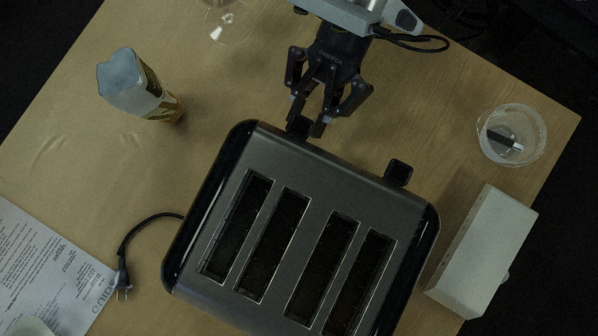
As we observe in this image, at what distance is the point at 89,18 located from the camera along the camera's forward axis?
169.2cm

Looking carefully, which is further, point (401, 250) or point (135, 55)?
point (135, 55)

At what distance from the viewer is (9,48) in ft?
5.51

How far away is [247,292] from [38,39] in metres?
1.27

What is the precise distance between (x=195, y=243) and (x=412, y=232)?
0.836ft

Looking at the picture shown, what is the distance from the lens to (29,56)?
1.68m

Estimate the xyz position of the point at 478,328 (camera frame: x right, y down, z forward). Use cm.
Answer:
(48.8, 43.8, 156.8)

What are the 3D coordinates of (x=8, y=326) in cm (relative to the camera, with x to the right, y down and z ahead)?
(-42.3, 23.1, 84.1)

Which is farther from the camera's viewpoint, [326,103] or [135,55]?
[326,103]

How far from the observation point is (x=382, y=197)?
685 millimetres

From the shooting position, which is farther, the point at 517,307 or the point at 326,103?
the point at 517,307

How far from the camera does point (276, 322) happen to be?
664 mm

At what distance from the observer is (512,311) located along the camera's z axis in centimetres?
157.5

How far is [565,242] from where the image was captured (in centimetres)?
160.2

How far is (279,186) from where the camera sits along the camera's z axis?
2.250 ft

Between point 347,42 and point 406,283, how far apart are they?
31.5 centimetres

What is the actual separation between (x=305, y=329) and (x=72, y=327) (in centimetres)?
38.5
